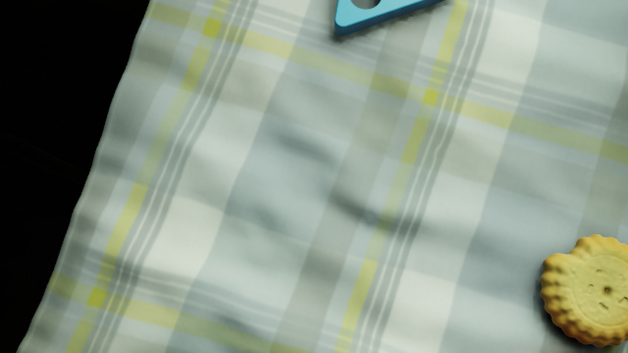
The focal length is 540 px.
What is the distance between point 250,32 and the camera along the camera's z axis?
216 millimetres

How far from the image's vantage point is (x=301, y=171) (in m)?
0.206

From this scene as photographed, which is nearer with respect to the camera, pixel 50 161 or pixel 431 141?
pixel 431 141

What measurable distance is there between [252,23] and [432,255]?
4.53 inches

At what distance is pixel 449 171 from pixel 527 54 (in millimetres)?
55

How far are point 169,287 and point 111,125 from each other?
68 millimetres

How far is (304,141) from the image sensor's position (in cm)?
20.6

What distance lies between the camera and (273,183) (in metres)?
0.203

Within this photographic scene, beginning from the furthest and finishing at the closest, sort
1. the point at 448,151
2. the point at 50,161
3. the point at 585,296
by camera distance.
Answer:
the point at 50,161 → the point at 448,151 → the point at 585,296

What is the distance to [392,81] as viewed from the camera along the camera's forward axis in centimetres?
21.1

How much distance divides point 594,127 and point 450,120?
0.054m

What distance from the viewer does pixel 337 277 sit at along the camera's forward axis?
0.198 m

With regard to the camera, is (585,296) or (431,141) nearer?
(585,296)

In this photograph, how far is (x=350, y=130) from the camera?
0.209m

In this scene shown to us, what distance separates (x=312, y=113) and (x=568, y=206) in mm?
102

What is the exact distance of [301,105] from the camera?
0.687ft

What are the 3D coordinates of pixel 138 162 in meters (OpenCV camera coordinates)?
(-0.066, -0.005, 0.204)

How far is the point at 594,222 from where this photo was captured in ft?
0.655

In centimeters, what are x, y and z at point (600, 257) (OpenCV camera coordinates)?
(9.9, 2.8, 18.8)

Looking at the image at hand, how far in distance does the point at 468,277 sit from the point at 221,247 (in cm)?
9.2

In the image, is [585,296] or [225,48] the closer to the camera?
[585,296]

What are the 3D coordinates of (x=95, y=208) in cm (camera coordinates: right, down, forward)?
(-8.1, 1.2, 20.1)

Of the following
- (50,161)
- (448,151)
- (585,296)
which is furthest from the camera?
(50,161)
